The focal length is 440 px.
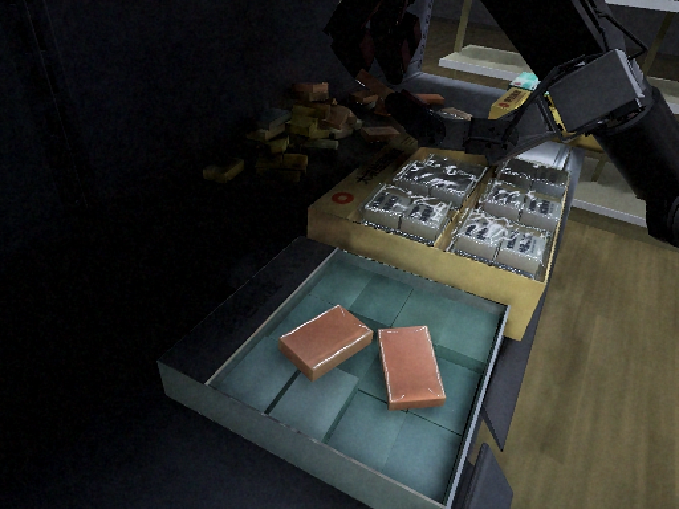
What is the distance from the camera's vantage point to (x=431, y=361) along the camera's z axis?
220mm

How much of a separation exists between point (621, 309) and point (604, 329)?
0.578 feet

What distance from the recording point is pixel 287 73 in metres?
0.484

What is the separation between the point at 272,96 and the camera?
1.558 ft

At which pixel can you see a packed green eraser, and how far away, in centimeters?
(468,333), 24.7 centimeters

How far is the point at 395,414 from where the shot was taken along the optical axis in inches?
8.29

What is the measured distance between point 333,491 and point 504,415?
0.389ft

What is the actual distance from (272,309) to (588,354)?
1615 millimetres

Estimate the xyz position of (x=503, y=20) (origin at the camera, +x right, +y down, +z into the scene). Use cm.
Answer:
(10.1, -14.4, 27.0)

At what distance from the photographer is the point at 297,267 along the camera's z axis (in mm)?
270

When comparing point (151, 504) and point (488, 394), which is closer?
point (151, 504)

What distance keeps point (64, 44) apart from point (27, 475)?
0.801 feet

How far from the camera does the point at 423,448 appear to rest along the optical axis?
197mm

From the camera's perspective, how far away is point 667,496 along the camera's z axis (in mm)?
1147

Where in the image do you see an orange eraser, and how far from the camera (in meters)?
(303,342), 0.219 meters

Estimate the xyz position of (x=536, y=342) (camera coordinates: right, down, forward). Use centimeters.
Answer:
(70.2, 31.4, 156.4)

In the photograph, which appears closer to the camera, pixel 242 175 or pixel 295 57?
pixel 242 175

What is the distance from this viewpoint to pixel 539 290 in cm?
24.8

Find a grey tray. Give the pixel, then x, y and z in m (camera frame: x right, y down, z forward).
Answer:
(279,289), at (-0.035, 0.020, 0.252)

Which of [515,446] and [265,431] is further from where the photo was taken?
[515,446]
